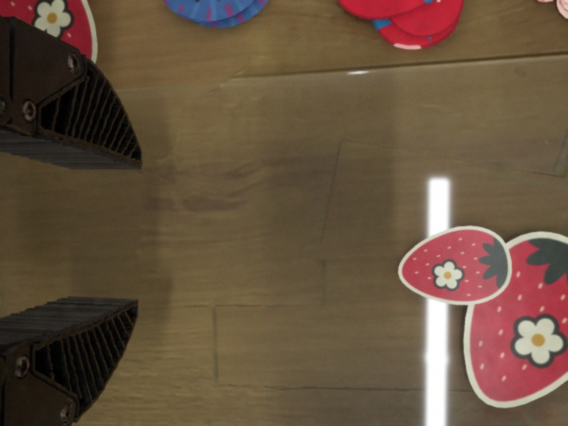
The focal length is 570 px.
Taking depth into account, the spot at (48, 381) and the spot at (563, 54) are 215 millimeters apart.
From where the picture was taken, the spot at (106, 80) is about 166 millimeters away.
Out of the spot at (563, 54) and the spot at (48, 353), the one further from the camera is the spot at (563, 54).
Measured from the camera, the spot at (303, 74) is 242 millimeters away.
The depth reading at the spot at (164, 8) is 253 millimeters.
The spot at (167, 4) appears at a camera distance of 249 millimeters.
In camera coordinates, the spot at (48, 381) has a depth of 138 millimeters.
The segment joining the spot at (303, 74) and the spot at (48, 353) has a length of 154 millimeters.
